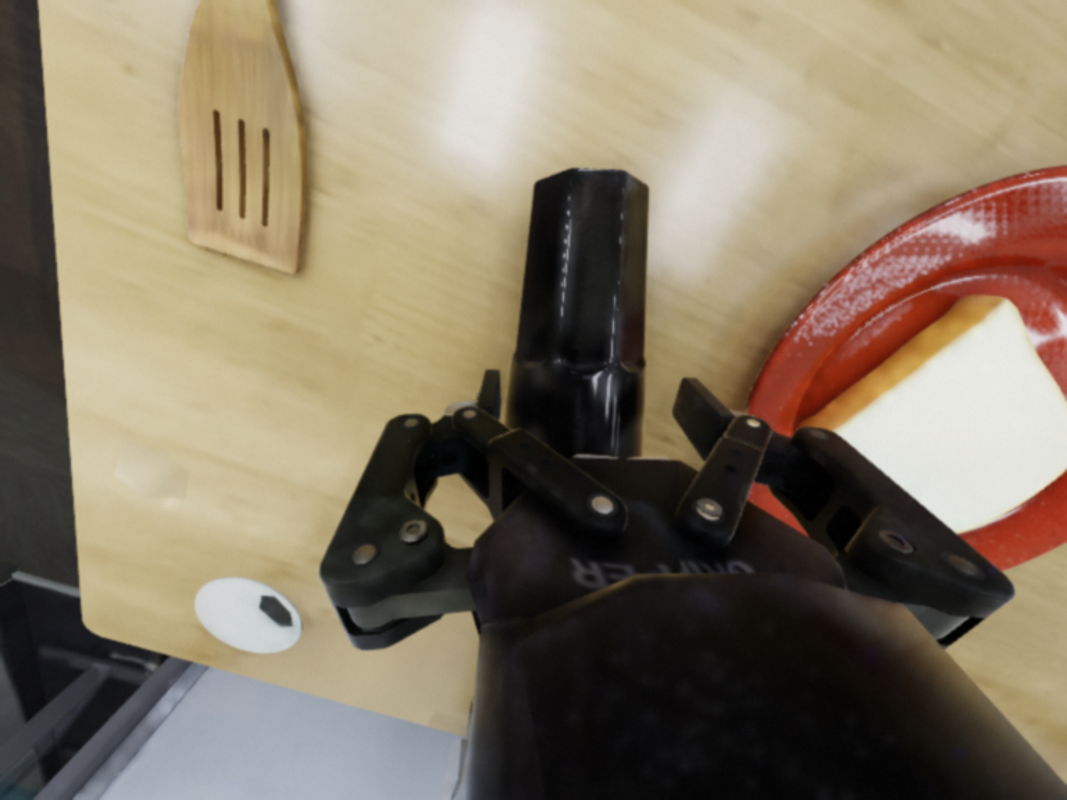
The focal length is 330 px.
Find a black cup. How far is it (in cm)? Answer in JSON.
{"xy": [600, 363], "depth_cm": 14.0}
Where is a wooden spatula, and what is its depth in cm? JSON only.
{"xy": [247, 170], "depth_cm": 16.9}
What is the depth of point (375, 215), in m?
0.181
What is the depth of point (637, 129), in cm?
16.5
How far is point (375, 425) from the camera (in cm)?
22.5
